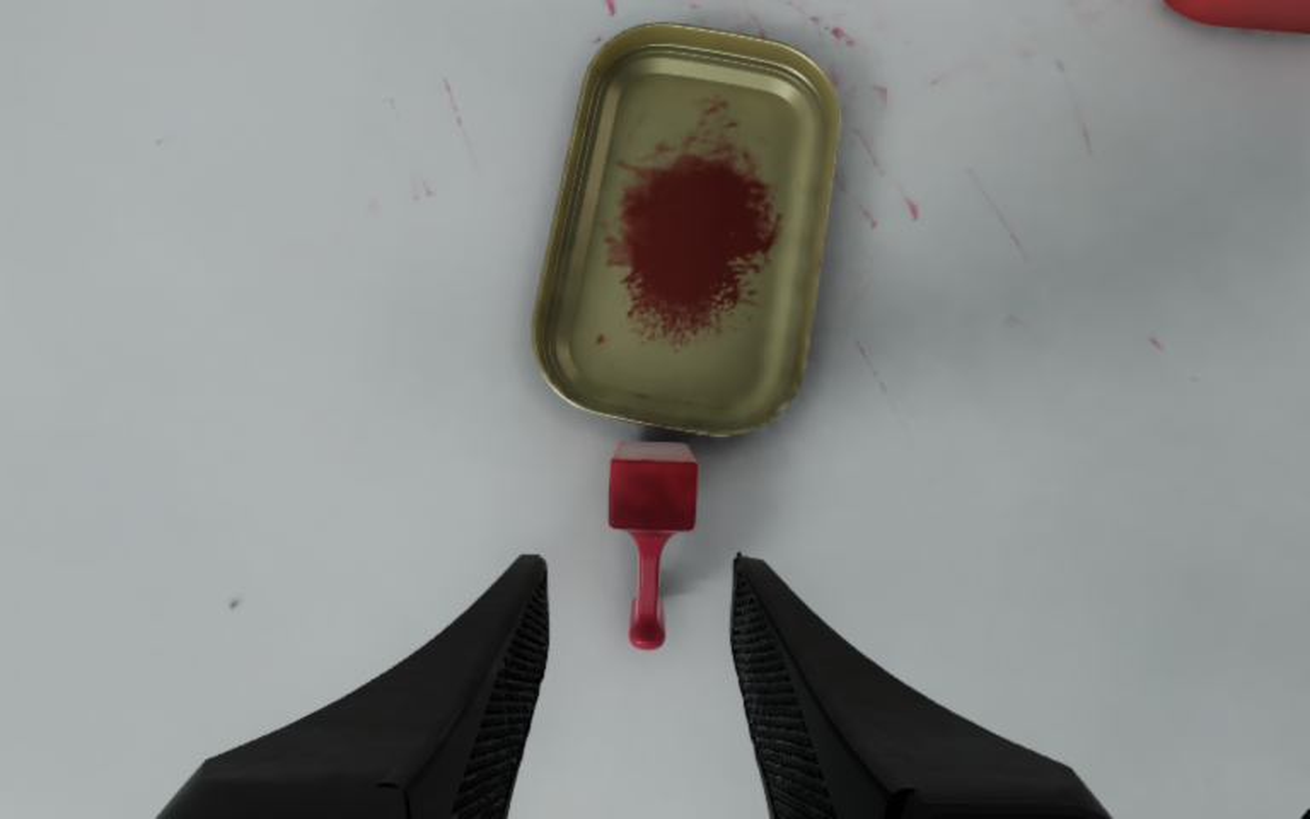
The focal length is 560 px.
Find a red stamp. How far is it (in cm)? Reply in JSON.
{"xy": [647, 478], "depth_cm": 13.4}
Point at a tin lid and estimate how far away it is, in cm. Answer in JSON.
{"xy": [662, 145], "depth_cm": 19.1}
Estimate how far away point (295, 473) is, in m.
0.176
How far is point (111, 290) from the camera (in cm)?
18.3
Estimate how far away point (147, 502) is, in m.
0.174
